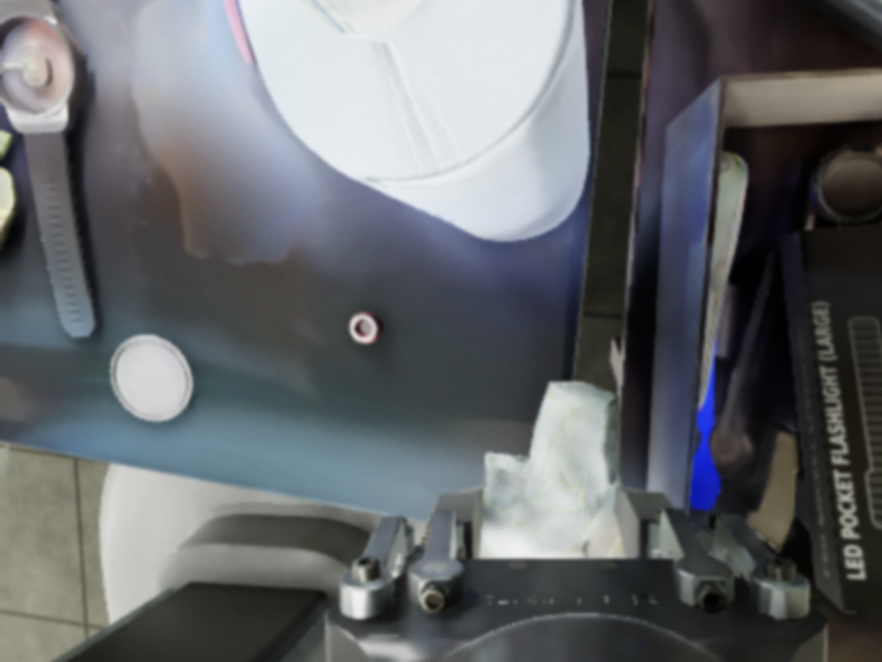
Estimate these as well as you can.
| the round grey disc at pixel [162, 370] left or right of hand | left |
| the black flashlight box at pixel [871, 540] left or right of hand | right |
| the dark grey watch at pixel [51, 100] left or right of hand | left |
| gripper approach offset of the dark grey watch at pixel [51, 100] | 5.8 cm |
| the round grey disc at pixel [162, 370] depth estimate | 30.4 cm |
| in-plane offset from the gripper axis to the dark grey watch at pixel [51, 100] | left by 23.1 cm, then up by 16.8 cm |
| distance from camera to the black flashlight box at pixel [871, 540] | 29.4 cm |
